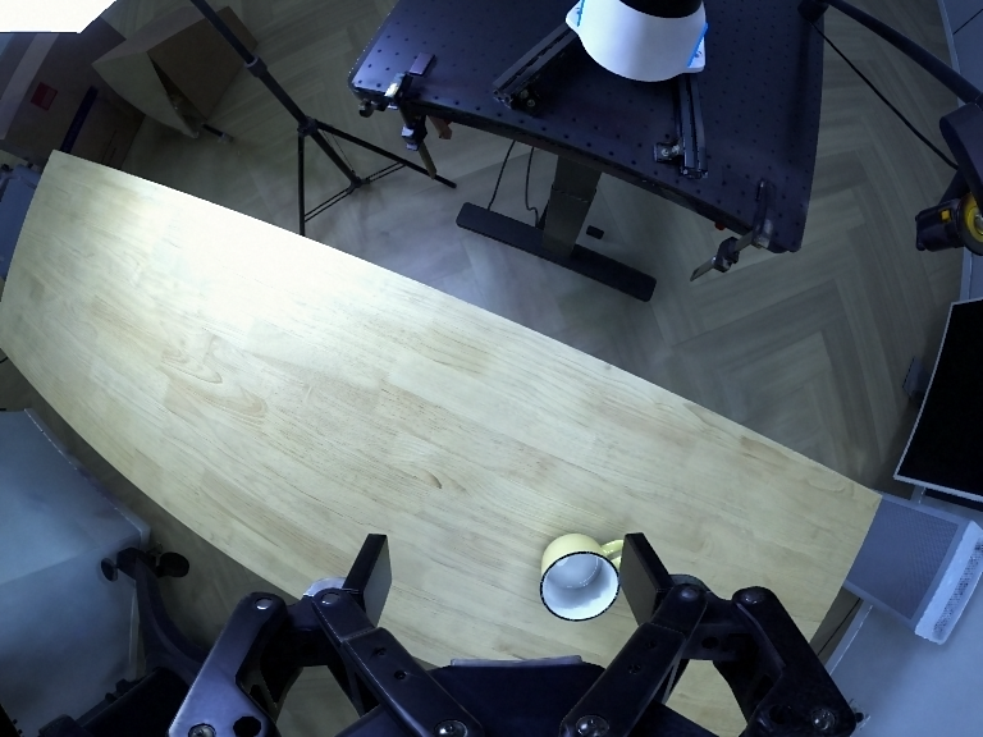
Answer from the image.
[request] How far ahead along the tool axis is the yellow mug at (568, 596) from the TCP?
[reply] ~32.6 cm
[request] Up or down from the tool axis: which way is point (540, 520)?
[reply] down
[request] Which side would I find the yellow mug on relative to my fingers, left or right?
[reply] right
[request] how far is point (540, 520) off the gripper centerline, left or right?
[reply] right by 6.0 cm
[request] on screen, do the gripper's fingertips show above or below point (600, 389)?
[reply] below
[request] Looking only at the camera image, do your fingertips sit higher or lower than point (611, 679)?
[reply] higher
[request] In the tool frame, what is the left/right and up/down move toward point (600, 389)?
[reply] right by 13.6 cm, down by 2.6 cm
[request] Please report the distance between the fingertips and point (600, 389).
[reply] ~43.0 cm
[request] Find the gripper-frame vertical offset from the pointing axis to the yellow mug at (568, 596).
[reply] down by 28.7 cm
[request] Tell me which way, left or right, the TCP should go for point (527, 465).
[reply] right
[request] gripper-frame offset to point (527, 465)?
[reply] right by 4.2 cm, down by 12.3 cm, forward by 39.5 cm
